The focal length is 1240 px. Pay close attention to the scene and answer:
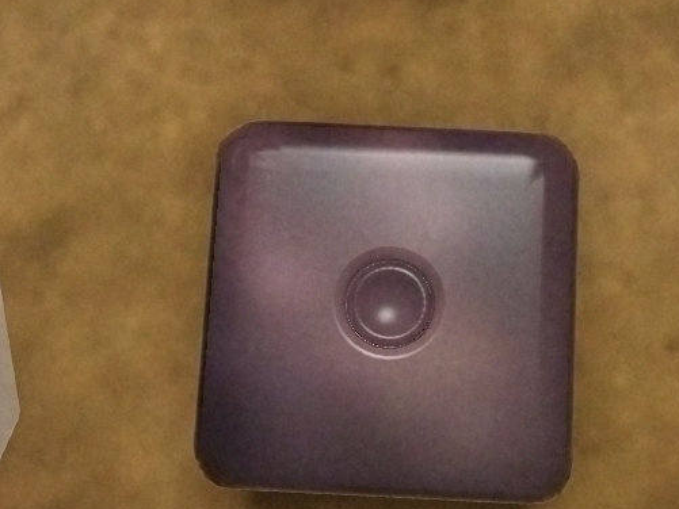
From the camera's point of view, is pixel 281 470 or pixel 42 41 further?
pixel 42 41

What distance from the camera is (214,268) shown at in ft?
0.39

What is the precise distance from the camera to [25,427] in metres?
0.15

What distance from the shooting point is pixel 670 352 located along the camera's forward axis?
15.0 centimetres

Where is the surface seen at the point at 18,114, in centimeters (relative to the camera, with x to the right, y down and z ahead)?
(-4.1, -1.8, 15.9)

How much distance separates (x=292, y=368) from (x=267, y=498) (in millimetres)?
39

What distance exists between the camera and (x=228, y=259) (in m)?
0.12

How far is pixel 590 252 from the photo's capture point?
0.499 feet

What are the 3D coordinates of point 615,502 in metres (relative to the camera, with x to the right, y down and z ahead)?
(0.033, 0.030, 0.147)

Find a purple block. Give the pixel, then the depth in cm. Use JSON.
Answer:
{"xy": [460, 366], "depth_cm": 11.5}

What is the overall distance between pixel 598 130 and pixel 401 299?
0.05 m

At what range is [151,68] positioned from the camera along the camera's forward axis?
15.9 centimetres

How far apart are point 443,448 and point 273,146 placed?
0.107 feet

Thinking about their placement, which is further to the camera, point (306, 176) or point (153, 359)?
point (153, 359)

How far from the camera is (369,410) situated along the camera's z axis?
115 millimetres

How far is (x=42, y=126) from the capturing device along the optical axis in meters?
0.16

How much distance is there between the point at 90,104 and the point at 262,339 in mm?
56

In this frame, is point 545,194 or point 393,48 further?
point 393,48
